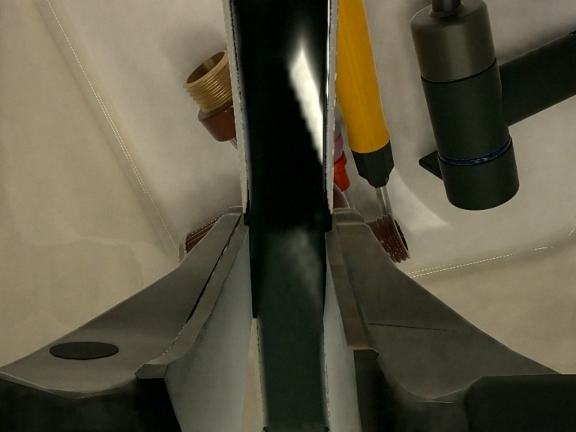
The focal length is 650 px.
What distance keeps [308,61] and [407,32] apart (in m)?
0.137

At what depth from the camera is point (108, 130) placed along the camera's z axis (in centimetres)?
25.1

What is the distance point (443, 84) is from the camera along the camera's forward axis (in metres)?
0.202

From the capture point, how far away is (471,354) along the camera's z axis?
0.071 m

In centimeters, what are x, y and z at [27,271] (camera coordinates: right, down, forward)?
(-7.5, 1.6, 18.8)

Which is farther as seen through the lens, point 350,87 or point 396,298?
point 350,87

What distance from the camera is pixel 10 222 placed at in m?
0.184

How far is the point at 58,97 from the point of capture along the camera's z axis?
8.74 inches

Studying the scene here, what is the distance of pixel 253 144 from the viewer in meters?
0.114

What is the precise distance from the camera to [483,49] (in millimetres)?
196

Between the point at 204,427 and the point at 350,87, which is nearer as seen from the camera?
the point at 204,427

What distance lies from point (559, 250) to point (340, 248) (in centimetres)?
20.4

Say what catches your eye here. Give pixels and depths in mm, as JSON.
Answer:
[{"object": "black faucet", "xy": [443, 28], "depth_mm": 191}]

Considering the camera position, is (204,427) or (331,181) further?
(331,181)

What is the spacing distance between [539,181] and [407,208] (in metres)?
0.055

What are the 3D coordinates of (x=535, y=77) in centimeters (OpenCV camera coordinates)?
(8.0, -4.5, 21.0)

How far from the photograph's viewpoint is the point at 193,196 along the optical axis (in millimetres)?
272
